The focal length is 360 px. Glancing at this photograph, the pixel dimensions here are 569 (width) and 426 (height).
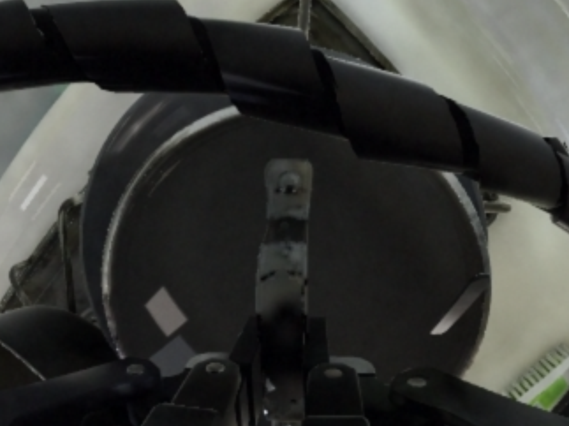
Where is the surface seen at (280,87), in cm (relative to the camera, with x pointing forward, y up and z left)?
(3.6, 1.3, 0.0)

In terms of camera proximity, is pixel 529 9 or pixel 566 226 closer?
pixel 566 226

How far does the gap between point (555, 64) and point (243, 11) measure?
0.22 m

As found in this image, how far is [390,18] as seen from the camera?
22.2 centimetres

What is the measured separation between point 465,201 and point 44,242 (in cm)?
30.5

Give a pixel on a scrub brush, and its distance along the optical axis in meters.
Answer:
[566, 363], 0.208 meters

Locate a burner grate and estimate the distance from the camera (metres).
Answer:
(60, 220), 0.218 metres

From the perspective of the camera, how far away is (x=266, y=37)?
0.115 feet

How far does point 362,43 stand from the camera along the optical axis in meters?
0.22

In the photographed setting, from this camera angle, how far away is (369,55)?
22.5 cm

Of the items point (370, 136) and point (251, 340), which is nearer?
point (370, 136)

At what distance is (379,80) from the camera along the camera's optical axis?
1.47 inches

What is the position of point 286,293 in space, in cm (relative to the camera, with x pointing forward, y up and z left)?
(10.0, -2.3, 0.0)

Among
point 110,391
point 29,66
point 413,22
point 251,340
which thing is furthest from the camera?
point 413,22

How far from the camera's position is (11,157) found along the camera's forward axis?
28.9 cm

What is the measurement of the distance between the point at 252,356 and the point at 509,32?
0.791ft

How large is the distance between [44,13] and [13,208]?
12.48 inches

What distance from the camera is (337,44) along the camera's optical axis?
0.23 meters

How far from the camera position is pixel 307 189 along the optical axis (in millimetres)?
128
